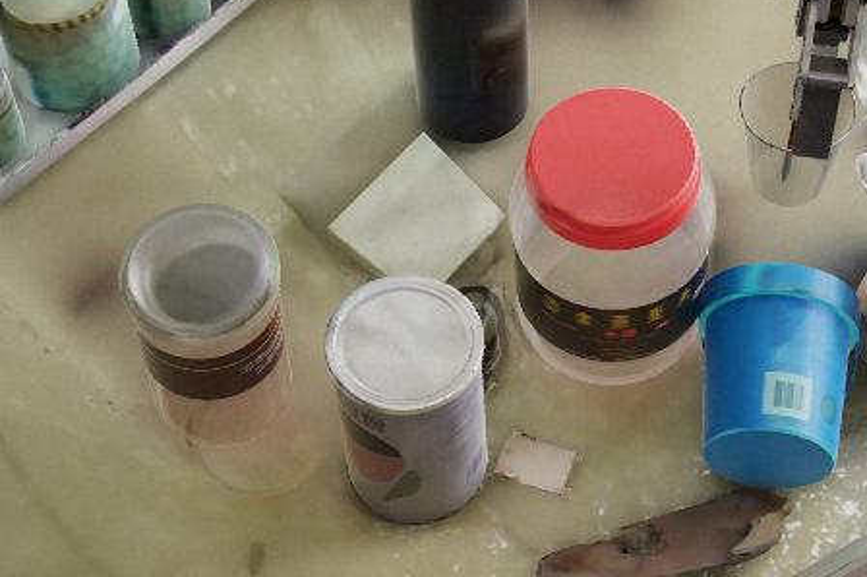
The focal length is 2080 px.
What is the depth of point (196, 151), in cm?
166.3
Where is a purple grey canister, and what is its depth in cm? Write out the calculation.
Pixel: (389, 328)
Opposite edges: (323, 344), (483, 344)
Size in the image = 483 - 323 = 160 px
Actual size ≈ 10.5 cm
Distance = focal length · actual size / size in the image = 2080 · 10.5 / 160 = 136.5 cm
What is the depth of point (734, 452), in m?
1.43
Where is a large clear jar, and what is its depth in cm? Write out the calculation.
Pixel: (629, 316)
Opposite edges: (514, 273), (707, 273)
Size in the image = 707 - 514 = 193 px
Actual size ≈ 13.7 cm
Distance = focal length · actual size / size in the image = 2080 · 13.7 / 193 = 147.6 cm
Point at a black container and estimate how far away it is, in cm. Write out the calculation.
Pixel: (455, 47)
Opposite edges: (408, 9), (527, 7)
Size in the image = √((527 - 408)² + (9 - 7)²) = 119 px
Actual size ≈ 9.0 cm
Distance = focal length · actual size / size in the image = 2080 · 9.0 / 119 = 157.3 cm
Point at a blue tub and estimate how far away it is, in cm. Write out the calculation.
Pixel: (790, 384)
Opposite edges: (779, 263), (779, 487)
Size in the image = 487 - 263 = 224 px
Actual size ≈ 15.9 cm
Distance = focal length · actual size / size in the image = 2080 · 15.9 / 224 = 147.6 cm
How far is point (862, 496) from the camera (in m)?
1.47
